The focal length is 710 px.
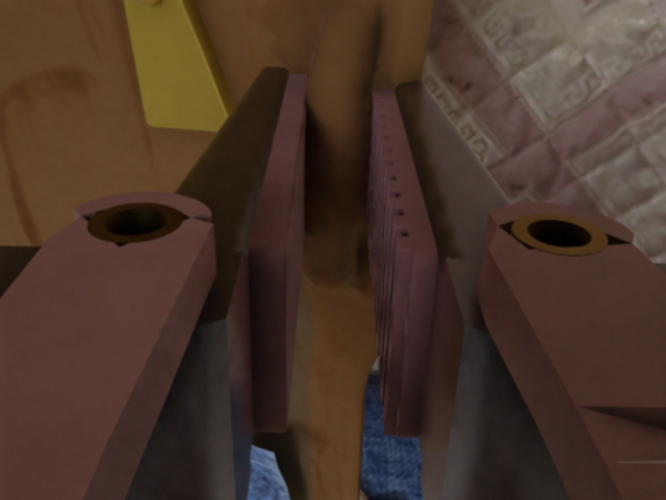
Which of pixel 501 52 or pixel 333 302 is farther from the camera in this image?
pixel 501 52

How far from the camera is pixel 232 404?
0.159 ft

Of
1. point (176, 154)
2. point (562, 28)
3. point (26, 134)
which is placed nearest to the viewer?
point (176, 154)

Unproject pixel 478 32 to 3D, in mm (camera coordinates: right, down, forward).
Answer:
(58, -87, 282)

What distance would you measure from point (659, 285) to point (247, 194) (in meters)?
0.035

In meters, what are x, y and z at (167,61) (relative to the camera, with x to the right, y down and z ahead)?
(-0.034, -0.038, 0.143)

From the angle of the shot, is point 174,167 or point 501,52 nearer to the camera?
point 174,167

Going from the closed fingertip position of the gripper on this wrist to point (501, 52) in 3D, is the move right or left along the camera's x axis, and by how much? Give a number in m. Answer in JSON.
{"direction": "right", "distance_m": 0.067}

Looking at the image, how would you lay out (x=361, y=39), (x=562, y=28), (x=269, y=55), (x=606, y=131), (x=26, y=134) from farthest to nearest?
(x=606, y=131), (x=562, y=28), (x=26, y=134), (x=269, y=55), (x=361, y=39)

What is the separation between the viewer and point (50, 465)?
2.7 cm

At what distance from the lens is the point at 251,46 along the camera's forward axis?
5.02 inches

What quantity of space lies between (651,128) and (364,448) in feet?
0.643

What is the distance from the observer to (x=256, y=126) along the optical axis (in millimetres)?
80

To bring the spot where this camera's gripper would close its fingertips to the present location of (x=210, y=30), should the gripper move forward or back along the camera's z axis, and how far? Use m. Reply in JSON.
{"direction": "forward", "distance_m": 0.027}

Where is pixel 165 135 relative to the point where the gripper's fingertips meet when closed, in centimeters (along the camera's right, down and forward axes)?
(-3.9, -1.0, 5.5)

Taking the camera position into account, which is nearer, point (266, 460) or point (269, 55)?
point (269, 55)

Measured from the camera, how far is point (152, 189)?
17.6 cm

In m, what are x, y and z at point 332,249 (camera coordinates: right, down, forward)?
(0.000, 0.000, 0.102)

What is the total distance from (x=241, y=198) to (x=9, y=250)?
0.019 m

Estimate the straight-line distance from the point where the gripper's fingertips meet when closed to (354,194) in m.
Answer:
0.015

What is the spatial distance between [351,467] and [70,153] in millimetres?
112

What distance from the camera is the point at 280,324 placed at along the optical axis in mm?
59

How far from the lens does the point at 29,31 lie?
0.171 meters

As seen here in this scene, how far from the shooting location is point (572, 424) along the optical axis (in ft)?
0.101

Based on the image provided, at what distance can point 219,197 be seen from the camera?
62 mm

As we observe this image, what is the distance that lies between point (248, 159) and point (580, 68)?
0.832 feet

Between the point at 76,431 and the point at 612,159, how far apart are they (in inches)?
12.68
